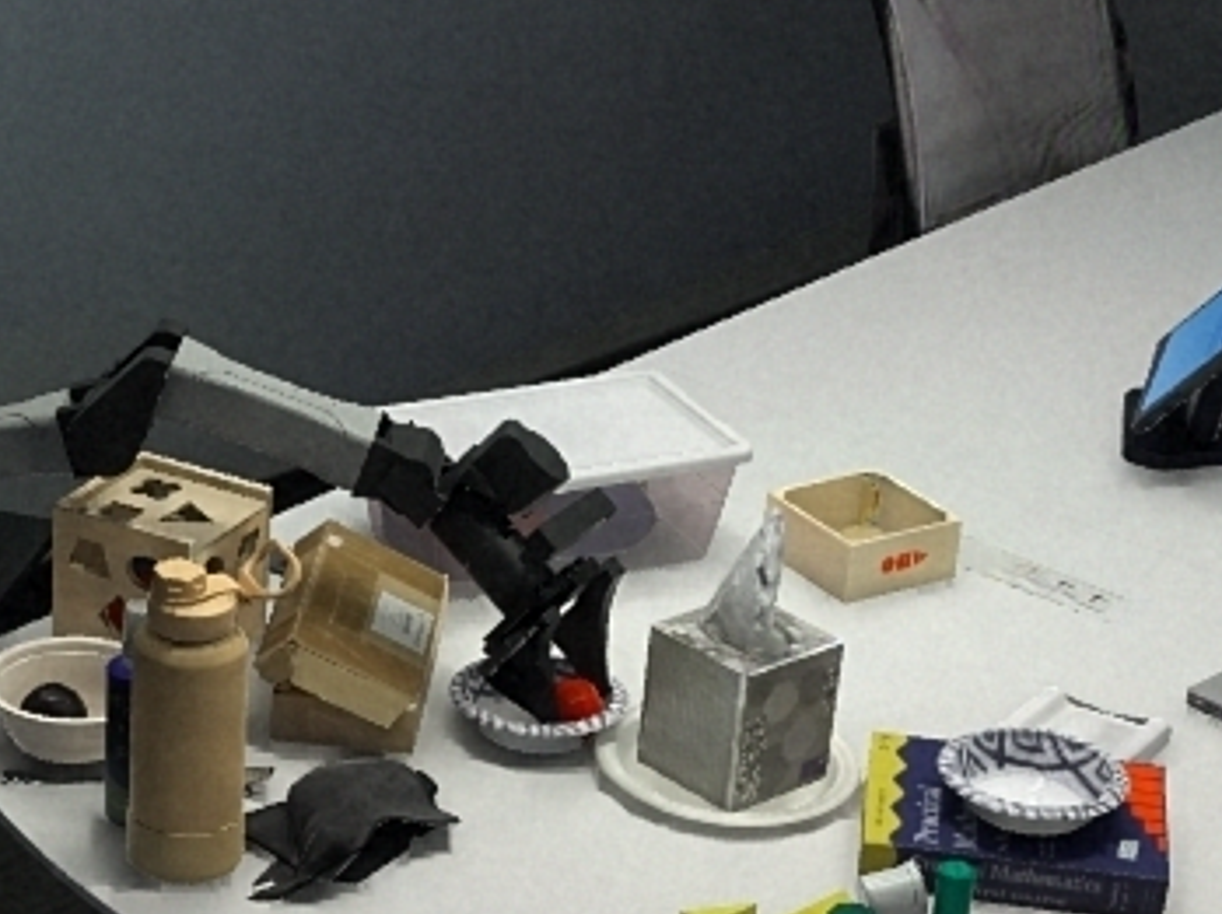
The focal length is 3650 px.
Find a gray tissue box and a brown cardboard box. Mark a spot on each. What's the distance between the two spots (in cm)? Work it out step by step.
Gray tissue box: pixel (751, 730), depth ≈ 296.8 cm
Brown cardboard box: pixel (348, 590), depth ≈ 316.1 cm
Difference across the image ≈ 34.7 cm
Depth difference = 316.1 − 296.8 = 19.3 cm
Distance = √(difference across the image² + depth difference²) = √(34.7² + 19.3²) = 39.7 cm
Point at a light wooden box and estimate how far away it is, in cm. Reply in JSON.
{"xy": [828, 523], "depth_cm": 348.1}
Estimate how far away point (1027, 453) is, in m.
3.68
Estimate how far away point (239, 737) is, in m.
2.83
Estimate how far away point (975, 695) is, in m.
3.21
